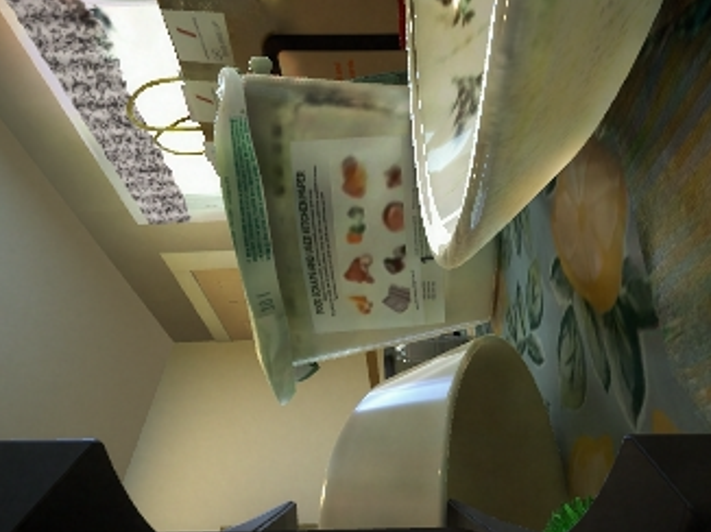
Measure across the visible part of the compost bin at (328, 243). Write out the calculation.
Actual size: about 24.0 cm
Opposite edges: (289, 76), (398, 344)
Size in pixels = sqrt((398 - 289)^2 + (344 - 76)^2) = 289 px
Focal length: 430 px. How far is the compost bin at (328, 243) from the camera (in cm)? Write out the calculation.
Depth = focal length * actual size / size in pixels = 430 * 24.0 / 289 = 35.7 cm
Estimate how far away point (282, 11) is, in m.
0.534
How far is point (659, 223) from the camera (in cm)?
13.8
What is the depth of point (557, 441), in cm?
24.0
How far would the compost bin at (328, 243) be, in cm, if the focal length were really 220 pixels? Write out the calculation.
Depth = focal length * actual size / size in pixels = 220 * 24.0 / 289 = 18.3 cm
